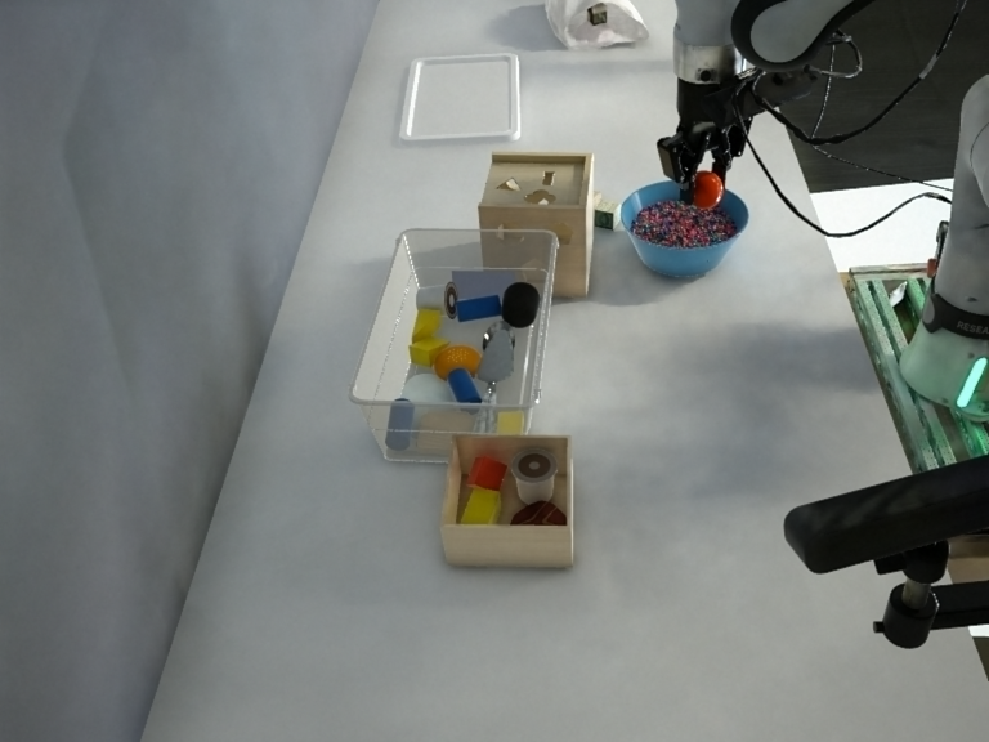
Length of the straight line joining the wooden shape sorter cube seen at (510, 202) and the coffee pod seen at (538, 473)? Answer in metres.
0.41
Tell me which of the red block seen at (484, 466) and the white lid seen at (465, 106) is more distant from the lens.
white lid
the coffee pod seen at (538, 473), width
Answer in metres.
0.04
